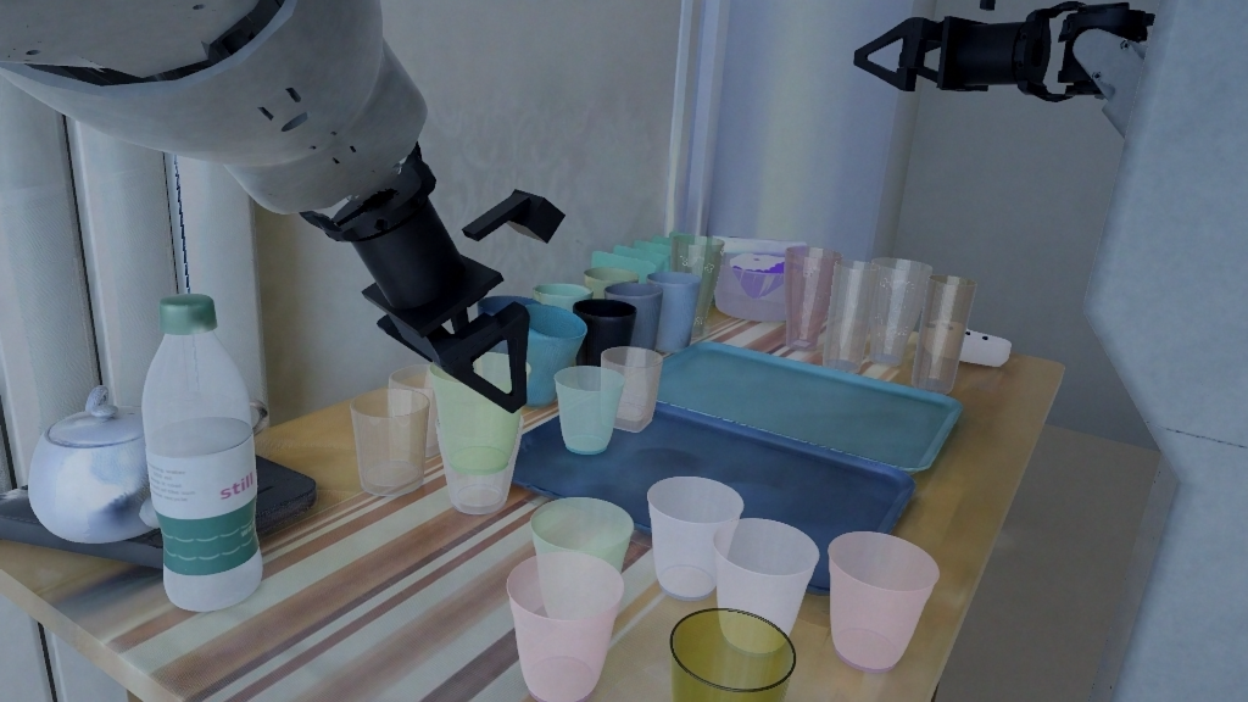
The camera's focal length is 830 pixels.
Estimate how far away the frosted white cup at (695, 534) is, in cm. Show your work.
Actual size ≈ 9.6 cm
Edge pixels: (695, 476), (695, 600)
Size in the image = 600 − 476 = 124 px
Distance from the camera = focal length × actual size / size in the image = 830 × 9.6 / 124 = 64.3 cm
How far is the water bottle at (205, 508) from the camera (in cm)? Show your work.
Actual size ≈ 19.6 cm
Edge pixels: (189, 335), (215, 610)
Size in the image = √((215 − 189)² + (610 − 335)²) = 276 px
Distance from the camera = focal length × actual size / size in the image = 830 × 19.6 / 276 = 58.9 cm
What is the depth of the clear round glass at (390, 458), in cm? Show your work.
Actual size ≈ 10.2 cm
Edge pixels: (390, 389), (390, 496)
Size in the image = 496 − 389 = 107 px
Distance from the camera = focal length × actual size / size in the image = 830 × 10.2 / 107 = 79.1 cm
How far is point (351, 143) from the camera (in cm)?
36.2
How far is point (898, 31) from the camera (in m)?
0.814
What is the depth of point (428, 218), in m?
0.526
